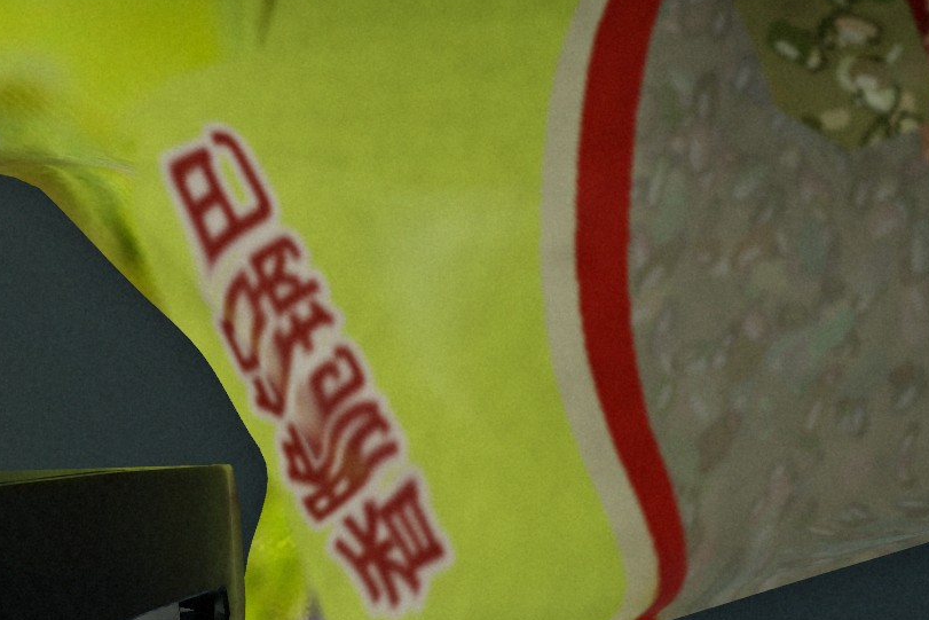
<question>Tell me the along-axis distance from the gripper's tips to point column 311, row 217.
A. 0.044 meters
B. 0.093 meters
C. 0.020 meters
D. 0.010 meters</question>
<answer>B</answer>
<question>From the wrist camera view, how far is the yellow snack bag @ column 608, row 268 from the fingertips?
A. 0.057 meters
B. 0.091 meters
C. 0.144 meters</question>
<answer>B</answer>
<question>In which direction and by how much should the end effector translate sideways to align with point column 833, row 618?
A. left: 0.023 meters
B. right: 0.023 meters</question>
<answer>B</answer>
<question>What lateral and vertical jog brings the TCP onto the line toward point column 311, row 217?
A. right: 0.058 meters and up: 0.006 meters
B. left: 0.058 meters and up: 0.006 meters</question>
<answer>B</answer>
<question>How far ahead, along the approach direction, is point column 833, row 618 from the gripper fingers?
A. 0.036 meters
B. 0.073 meters
C. 0.149 meters
D. 0.303 meters</question>
<answer>C</answer>
